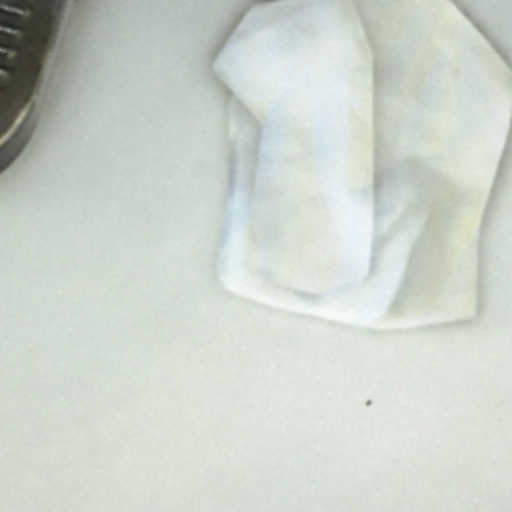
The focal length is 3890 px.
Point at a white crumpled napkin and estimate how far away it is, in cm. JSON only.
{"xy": [328, 160], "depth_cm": 184.4}
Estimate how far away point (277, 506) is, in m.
1.797
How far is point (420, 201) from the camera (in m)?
1.851
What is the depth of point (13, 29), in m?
1.831
